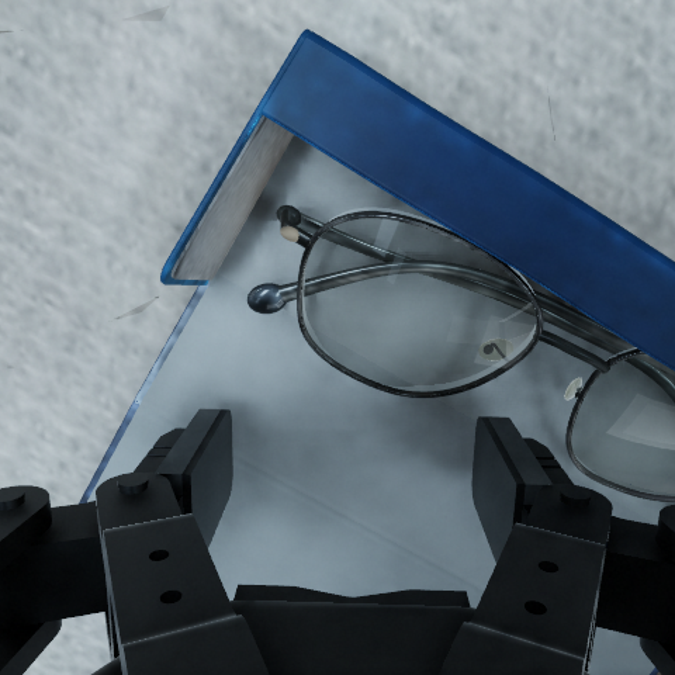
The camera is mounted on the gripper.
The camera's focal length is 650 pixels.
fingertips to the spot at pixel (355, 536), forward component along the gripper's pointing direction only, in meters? 0.010 meters from the fingertips.
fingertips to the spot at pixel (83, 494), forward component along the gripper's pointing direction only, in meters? 0.010 meters from the fingertips.
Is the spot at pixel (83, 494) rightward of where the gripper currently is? no
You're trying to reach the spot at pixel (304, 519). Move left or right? Left, that's it.
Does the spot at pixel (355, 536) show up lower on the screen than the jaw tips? Yes.
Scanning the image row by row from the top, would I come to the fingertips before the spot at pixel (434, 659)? Yes.
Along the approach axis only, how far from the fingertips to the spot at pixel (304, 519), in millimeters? 10 millimeters ahead.
